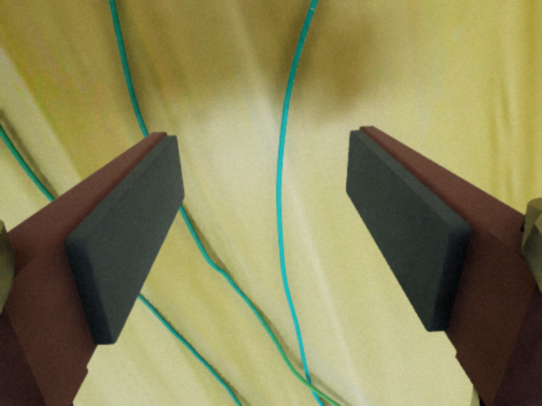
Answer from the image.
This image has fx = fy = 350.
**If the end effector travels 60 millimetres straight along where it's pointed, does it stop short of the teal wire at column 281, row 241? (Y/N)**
N

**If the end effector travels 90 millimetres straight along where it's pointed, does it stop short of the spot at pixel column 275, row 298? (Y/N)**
N

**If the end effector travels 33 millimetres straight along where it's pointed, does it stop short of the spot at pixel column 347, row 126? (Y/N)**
Y

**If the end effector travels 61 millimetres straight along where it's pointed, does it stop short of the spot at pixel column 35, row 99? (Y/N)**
N

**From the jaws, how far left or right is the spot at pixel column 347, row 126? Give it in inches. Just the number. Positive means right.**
1.4

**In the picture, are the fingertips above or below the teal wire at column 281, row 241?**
above

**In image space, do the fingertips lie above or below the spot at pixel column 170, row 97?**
below

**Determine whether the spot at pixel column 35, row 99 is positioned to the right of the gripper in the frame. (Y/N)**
N

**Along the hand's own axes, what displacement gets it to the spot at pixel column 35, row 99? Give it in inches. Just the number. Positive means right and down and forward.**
-3.6, -0.5, 1.9

